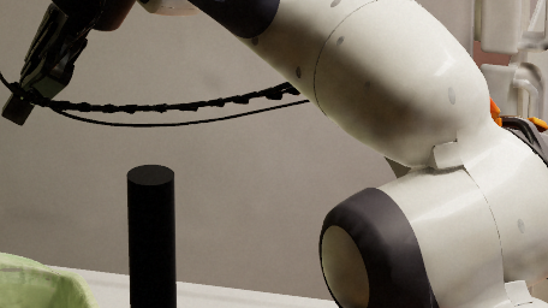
- distant one of point x=395, y=264, point x=162, y=11: Point x=162, y=11.
- distant one of point x=34, y=90, point x=524, y=64: Point x=524, y=64.
- lens-to-point x=424, y=224 distance: 2.03 m.
- depth to point x=392, y=273: 2.02 m.
- estimated 3D distance, point x=424, y=224 to point x=34, y=90: 0.44 m.
- viewer distance to point x=347, y=262: 2.03 m.
- distance between point x=347, y=262 and point x=395, y=264: 0.04 m.
